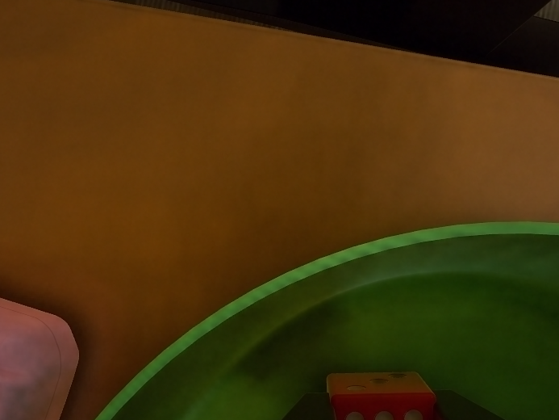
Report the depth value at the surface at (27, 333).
10.5 centimeters
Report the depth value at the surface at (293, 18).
76.0 centimeters
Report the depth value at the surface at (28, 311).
11.4 centimeters
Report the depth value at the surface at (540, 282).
11.2 centimeters
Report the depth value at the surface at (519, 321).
12.3 centimeters
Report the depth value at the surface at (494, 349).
12.3 centimeters
